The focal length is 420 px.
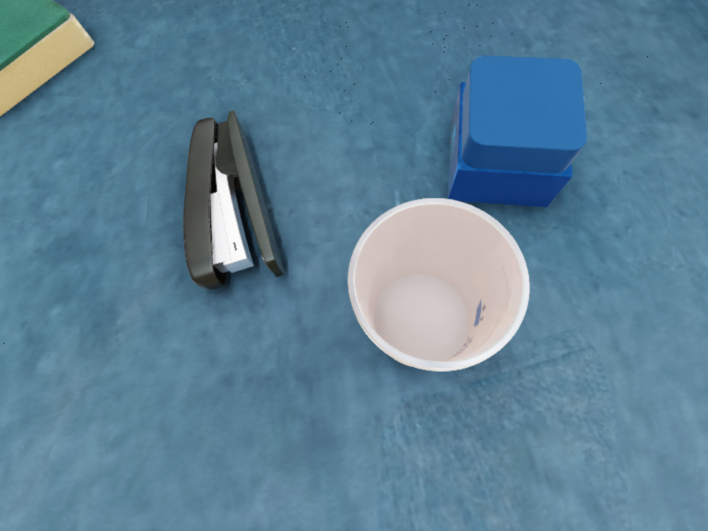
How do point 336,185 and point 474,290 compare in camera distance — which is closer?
point 474,290

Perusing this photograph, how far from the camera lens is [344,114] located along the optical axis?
0.31 m

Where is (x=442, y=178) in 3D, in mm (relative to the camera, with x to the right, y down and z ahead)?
(61, -60, 287)

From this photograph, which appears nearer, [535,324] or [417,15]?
[535,324]

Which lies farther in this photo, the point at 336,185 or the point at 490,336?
the point at 336,185

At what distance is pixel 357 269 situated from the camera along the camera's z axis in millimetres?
179

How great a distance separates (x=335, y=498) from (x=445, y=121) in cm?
25.6

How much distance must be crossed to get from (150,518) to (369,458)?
0.12m

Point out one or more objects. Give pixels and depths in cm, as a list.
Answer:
- white cup (442, 291): 25.0 cm
- black stapler (208, 245): 25.0 cm
- blue box (532, 157): 22.9 cm

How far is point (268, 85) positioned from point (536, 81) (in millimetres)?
194

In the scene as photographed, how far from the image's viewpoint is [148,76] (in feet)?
1.09

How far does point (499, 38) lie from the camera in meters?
0.33

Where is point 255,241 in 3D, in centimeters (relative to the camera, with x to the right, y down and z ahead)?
(-6.6, -1.6, 27.9)

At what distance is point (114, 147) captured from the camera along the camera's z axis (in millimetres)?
312

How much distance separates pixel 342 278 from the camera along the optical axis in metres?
0.27

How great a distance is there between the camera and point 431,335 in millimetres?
242

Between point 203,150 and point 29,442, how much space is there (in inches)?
8.04

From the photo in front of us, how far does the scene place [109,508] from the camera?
0.757 feet
